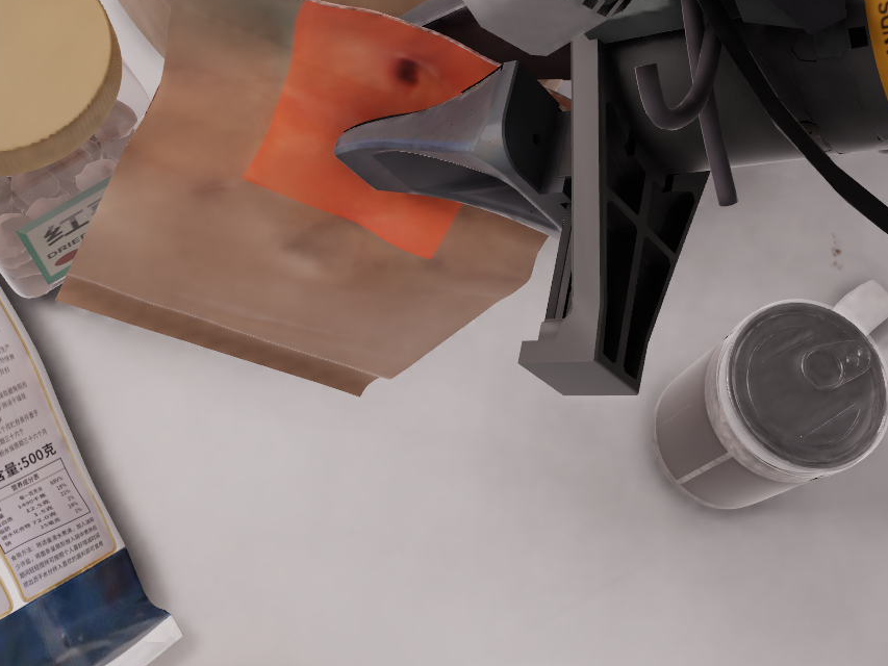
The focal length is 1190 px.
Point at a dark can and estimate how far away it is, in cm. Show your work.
Location: (805, 415)
Endpoints: (753, 312), (855, 463)
Apparent size = √((855 - 753)² + (463 - 312)²) = 182 px
True size ≈ 7.5 cm
Distance = focal length · true size / apparent size = 1190 · 7.5 / 182 = 49.0 cm
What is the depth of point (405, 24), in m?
0.303
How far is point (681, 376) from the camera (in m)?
0.594
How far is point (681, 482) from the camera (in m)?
0.594
